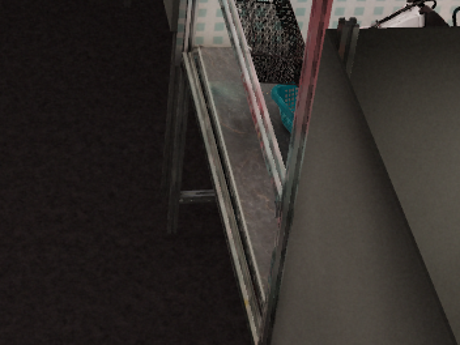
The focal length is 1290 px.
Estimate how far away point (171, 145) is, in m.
4.294
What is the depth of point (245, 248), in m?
3.271
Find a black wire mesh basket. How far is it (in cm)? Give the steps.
Pixel: (281, 7)
Edge pixels: (243, 29), (293, 13)
Span in pixels = √((293 - 243)² + (29 - 13)²) = 52 px
Actual span ≈ 13.6 cm
Distance from the camera = focal length · actual span / span in pixels = 1290 · 13.6 / 52 = 337.4 cm
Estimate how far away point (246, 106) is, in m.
3.599
